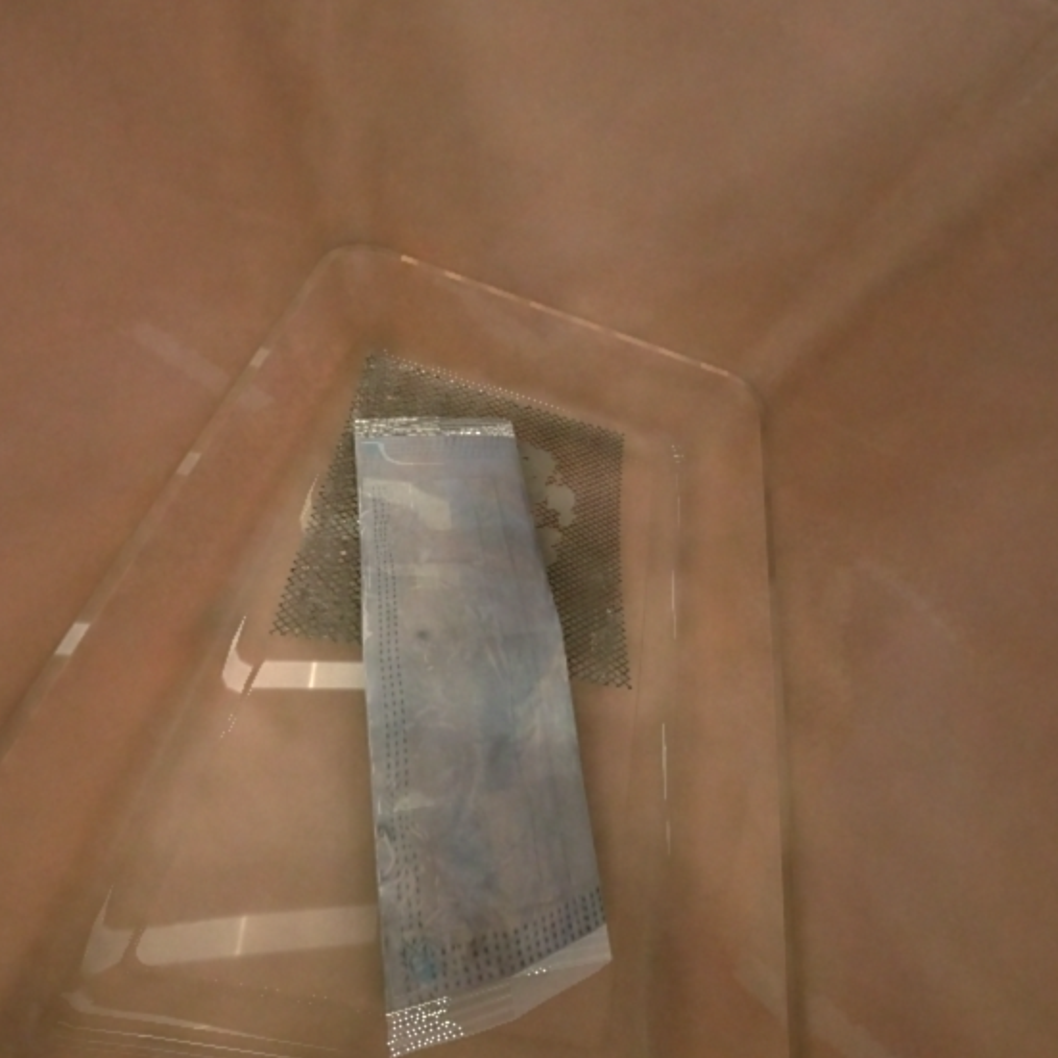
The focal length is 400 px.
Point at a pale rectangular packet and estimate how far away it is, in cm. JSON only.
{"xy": [473, 905], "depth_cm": 10.5}
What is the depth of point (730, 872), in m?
0.114
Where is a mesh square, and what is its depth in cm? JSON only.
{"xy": [546, 463], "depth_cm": 18.1}
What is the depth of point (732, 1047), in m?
0.099
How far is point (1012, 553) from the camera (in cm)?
8.1
